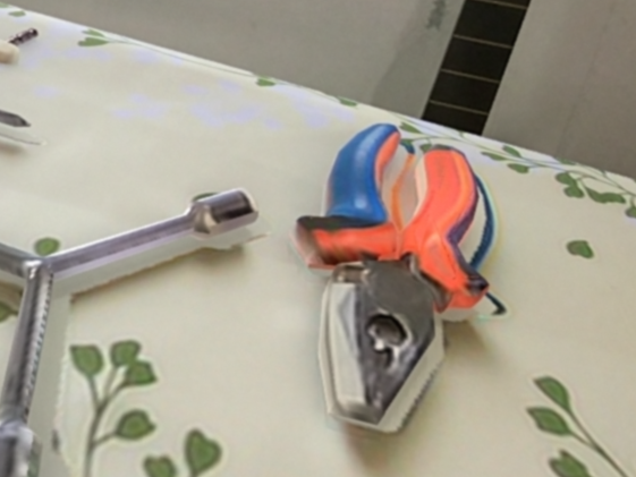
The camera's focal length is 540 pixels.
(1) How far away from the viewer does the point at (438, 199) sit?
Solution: About 22.3 centimetres
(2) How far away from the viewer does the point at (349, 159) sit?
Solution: About 22.6 centimetres
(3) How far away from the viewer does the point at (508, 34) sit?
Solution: About 45.5 centimetres
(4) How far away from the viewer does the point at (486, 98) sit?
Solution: About 47.4 centimetres
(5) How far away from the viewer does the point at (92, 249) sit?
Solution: About 14.4 centimetres
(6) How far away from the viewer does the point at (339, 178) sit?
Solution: About 21.3 centimetres
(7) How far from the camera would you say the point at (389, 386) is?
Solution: About 14.9 centimetres
